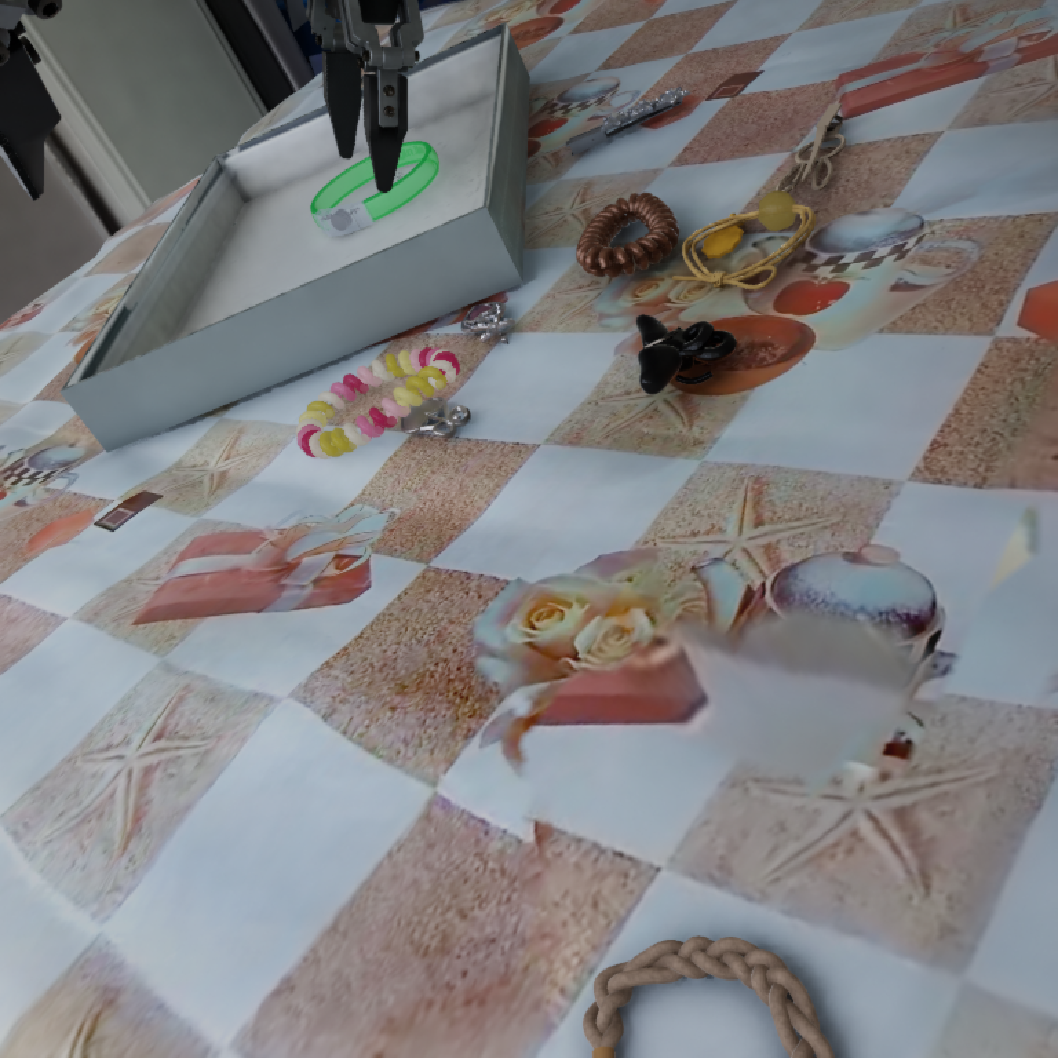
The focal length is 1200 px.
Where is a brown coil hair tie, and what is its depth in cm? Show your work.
Location: (609, 261)
Edges: (575, 259), (673, 214)
Span in pixels = sqrt((673 - 575)**2 + (259 - 214)**2) = 108 px
Real span ~ 4.5 cm
Depth = focal length * real span / span in pixels = 1200 * 4.5 / 108 = 50.0 cm
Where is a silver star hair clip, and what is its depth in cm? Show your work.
Location: (668, 98)
Edges: (566, 147), (681, 90)
Span in pixels = sqrt((681 - 566)**2 + (147 - 90)**2) = 128 px
Real span ~ 6.4 cm
Depth = focal length * real span / span in pixels = 1200 * 6.4 / 128 = 60.0 cm
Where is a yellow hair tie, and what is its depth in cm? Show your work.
Location: (779, 218)
Edges: (689, 280), (815, 214)
Span in pixels = sqrt((815 - 689)**2 + (280 - 214)**2) = 142 px
Real span ~ 5.2 cm
Depth = focal length * real span / span in pixels = 1200 * 5.2 / 142 = 43.9 cm
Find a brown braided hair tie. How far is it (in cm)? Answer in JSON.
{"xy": [595, 1020], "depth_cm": 23.7}
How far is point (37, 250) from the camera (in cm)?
192.9
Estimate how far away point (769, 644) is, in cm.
30.5
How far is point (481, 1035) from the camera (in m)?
0.249
